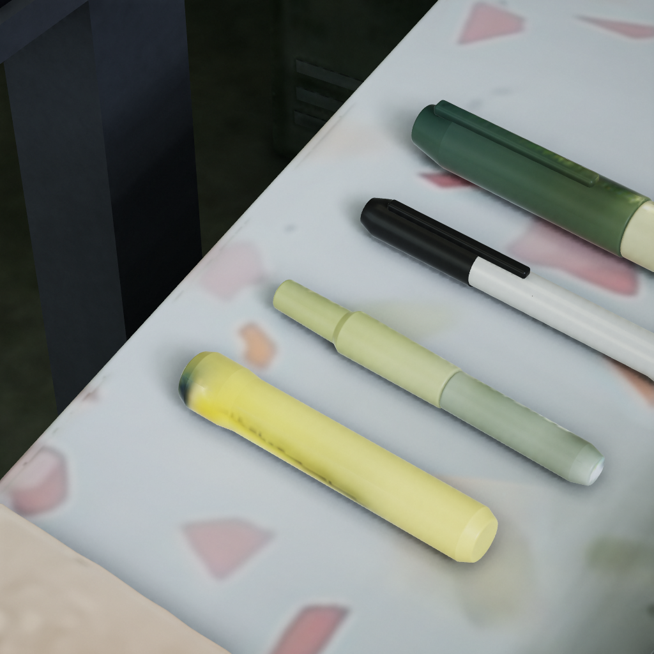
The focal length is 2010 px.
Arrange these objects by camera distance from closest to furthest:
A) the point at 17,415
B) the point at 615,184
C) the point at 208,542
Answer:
the point at 208,542 → the point at 615,184 → the point at 17,415

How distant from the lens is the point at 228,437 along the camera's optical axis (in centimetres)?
44.0

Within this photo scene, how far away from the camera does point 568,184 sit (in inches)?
18.65

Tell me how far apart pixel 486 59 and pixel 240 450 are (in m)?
0.148

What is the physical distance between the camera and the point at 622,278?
18.64 inches

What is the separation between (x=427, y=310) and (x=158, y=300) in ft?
0.836

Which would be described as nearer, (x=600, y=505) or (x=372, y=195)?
(x=600, y=505)

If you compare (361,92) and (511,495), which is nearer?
(511,495)

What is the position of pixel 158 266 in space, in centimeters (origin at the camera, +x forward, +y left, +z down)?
(69.7, 5.9, -2.1)

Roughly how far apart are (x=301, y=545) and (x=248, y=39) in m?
1.201

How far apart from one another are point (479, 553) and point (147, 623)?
7.4 centimetres

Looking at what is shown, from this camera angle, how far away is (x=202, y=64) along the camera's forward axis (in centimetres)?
156.6

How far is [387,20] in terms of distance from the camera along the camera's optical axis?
1351 mm

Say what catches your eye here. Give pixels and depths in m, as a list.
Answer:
- yellow highlighter [220, 393]: 0.432 m
- green highlighter [381, 353]: 0.444 m

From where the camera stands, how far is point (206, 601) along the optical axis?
410mm

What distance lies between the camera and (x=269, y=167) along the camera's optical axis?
1.482 metres

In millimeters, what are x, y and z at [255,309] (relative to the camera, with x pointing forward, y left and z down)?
(467, 17, -4)

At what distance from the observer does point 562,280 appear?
1.552ft
